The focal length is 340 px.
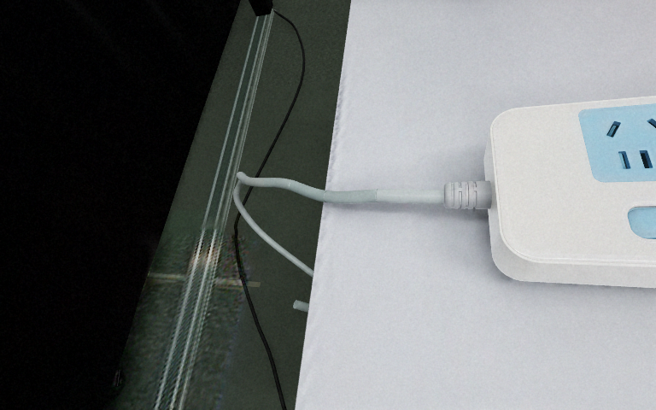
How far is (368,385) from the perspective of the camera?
15.3 centimetres

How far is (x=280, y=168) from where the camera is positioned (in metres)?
1.097

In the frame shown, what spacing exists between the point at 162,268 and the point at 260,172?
0.422m

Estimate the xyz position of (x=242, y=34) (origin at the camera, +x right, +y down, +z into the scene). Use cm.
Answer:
(-38.2, -75.7, 150.7)

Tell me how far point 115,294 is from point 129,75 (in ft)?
2.015

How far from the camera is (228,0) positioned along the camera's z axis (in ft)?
4.921

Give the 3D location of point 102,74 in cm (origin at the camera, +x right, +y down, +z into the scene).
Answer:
(-59.5, -34.4, 89.6)

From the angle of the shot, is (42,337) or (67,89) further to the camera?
(67,89)

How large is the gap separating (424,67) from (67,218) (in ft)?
2.895

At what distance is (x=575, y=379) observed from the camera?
0.134 metres

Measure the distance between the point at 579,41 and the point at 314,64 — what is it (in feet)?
3.870

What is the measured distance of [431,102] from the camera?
0.215 metres

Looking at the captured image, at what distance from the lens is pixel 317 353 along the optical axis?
16.5 centimetres

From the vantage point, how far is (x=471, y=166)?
187mm

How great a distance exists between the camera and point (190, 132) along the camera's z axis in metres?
1.234

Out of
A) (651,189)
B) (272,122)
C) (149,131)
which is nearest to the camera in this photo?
(651,189)

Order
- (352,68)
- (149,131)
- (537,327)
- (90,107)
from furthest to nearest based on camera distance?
1. (149,131)
2. (90,107)
3. (352,68)
4. (537,327)

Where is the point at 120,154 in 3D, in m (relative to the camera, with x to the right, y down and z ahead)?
(-0.578, -0.142, 0.946)

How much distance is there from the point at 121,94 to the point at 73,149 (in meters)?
0.233

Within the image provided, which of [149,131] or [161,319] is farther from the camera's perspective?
[149,131]

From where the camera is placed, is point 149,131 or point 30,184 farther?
point 149,131

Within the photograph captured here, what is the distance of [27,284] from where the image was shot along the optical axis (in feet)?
2.322

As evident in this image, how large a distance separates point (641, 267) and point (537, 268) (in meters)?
0.029
